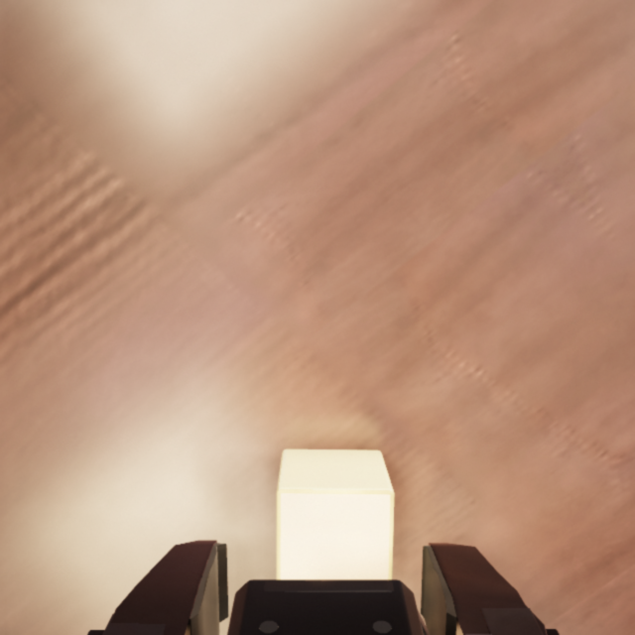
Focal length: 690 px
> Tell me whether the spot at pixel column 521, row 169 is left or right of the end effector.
right
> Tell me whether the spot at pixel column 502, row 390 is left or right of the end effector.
right
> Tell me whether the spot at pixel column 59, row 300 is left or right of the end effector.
left
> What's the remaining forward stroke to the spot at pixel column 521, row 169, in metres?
roughly 0.025 metres
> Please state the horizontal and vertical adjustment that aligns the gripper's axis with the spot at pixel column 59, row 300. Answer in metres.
0.071 metres left, 0.065 metres up
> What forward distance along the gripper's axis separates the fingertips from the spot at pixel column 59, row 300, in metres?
roughly 0.025 metres
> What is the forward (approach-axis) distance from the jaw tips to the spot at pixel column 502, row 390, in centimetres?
roughly 2.3 centimetres
